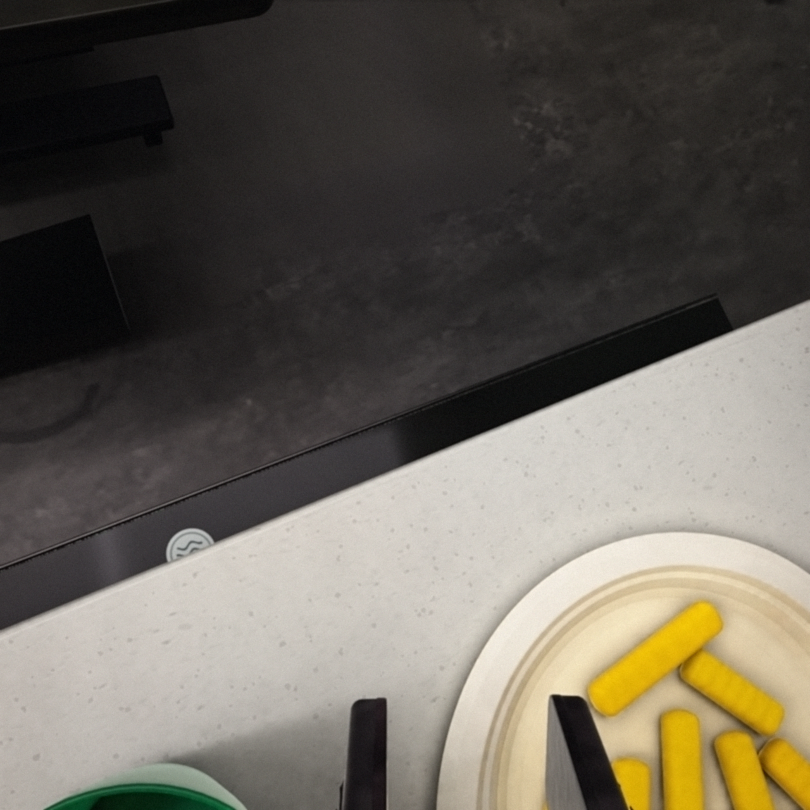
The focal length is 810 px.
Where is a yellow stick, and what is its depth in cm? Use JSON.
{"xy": [697, 629], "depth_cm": 27.7}
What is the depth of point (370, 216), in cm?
124.7
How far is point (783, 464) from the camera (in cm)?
31.1
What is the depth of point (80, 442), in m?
1.093
